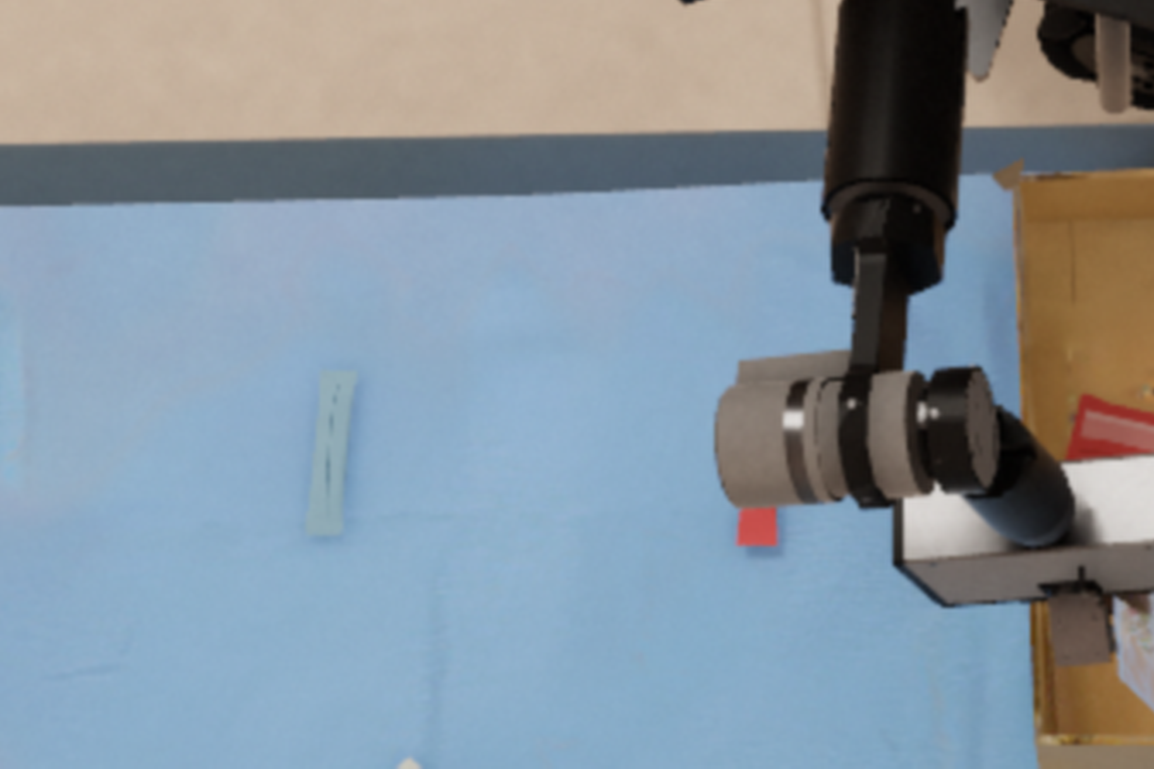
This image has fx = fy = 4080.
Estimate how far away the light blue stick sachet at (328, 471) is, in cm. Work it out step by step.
Real size ≈ 9.4 cm
Edges: (323, 535), (338, 371)
Size in pixels = sqrt((338 - 323)^2 + (535 - 371)^2) = 165 px
Distance from the camera = focal length * real size / size in pixels = 4080 * 9.4 / 165 = 232.4 cm
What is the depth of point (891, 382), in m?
1.783
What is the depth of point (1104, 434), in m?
2.201
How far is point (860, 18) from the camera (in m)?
1.889
